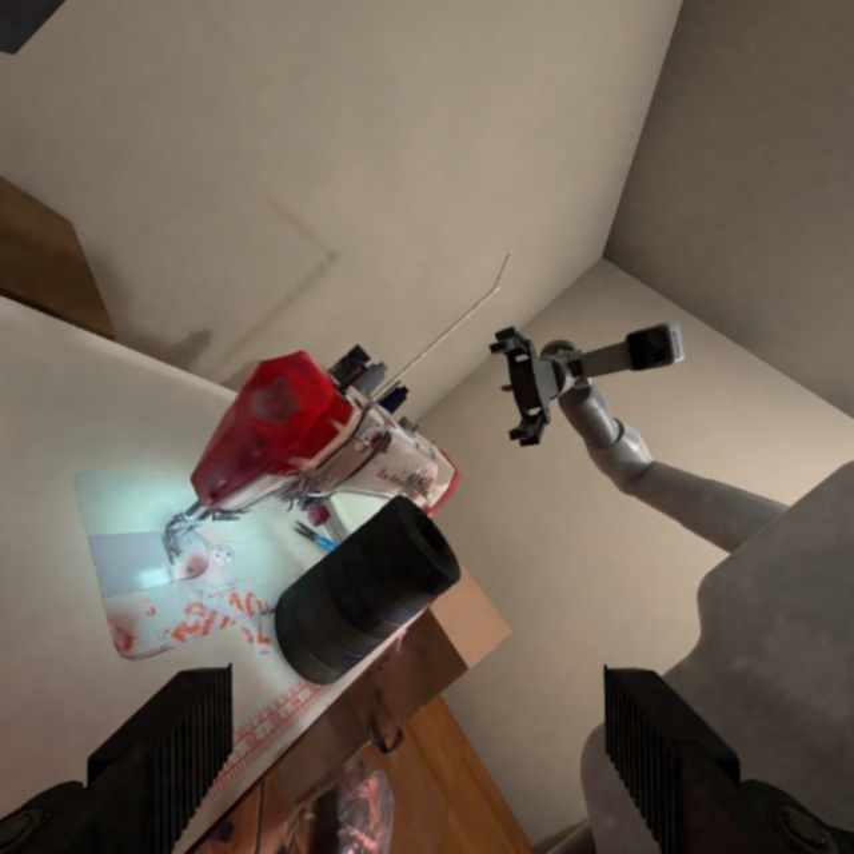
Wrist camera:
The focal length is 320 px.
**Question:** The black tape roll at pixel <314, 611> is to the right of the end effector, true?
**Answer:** No.

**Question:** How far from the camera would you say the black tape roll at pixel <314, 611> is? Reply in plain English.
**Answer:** Close to 315 millimeters.

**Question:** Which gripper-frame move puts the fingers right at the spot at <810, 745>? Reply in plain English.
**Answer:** Roughly 181 millimeters right, 95 millimeters down and 86 millimeters forward.

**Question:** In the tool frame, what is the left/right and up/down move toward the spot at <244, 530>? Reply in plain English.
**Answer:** The in-plane displacement from the gripper axis to the spot at <244, 530> amounts to 222 millimeters left and 70 millimeters down.

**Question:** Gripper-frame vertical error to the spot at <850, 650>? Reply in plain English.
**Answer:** The gripper's vertical error to the spot at <850, 650>, expressed in its own frame, is 53 millimeters down.

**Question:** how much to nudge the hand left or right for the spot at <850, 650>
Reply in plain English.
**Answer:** Something like 206 millimeters right.

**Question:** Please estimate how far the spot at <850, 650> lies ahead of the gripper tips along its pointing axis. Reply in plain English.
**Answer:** 90 millimeters or so.

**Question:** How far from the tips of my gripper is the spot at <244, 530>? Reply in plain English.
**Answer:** That's about 400 millimeters.

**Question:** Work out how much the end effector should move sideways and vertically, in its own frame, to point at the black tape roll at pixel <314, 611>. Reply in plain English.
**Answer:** The sideways and vertical offset from the gripper's axis to the black tape roll at pixel <314, 611> is 111 millimeters left and 128 millimeters down.

